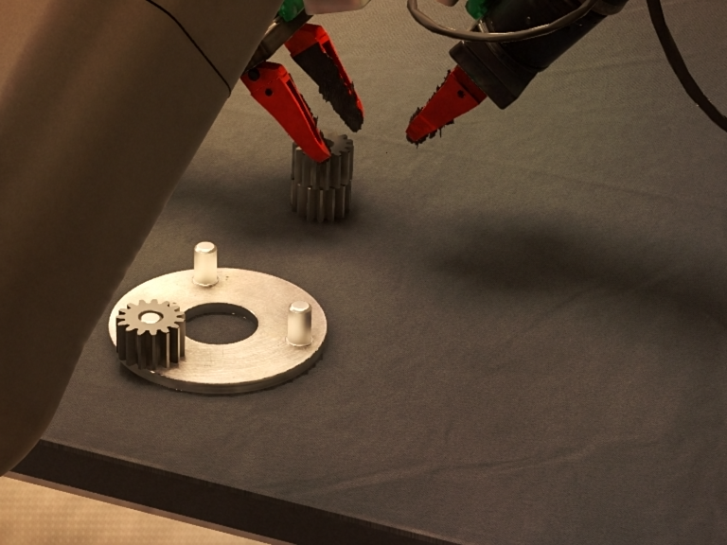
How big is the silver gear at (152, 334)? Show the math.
True span ~ 4.2 cm
Edge pixels: (116, 334), (185, 334)
Span in pixels = 185 - 116 = 69 px
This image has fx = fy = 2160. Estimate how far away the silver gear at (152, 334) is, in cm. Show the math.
Distance from the camera = focal length * true span / span in pixels = 2160 * 4.2 / 69 = 131.5 cm
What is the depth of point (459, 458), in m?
1.26
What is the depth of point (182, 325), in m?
1.31
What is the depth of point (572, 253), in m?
1.47
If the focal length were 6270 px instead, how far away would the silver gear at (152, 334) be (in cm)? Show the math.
Distance from the camera = focal length * true span / span in pixels = 6270 * 4.2 / 69 = 381.7 cm
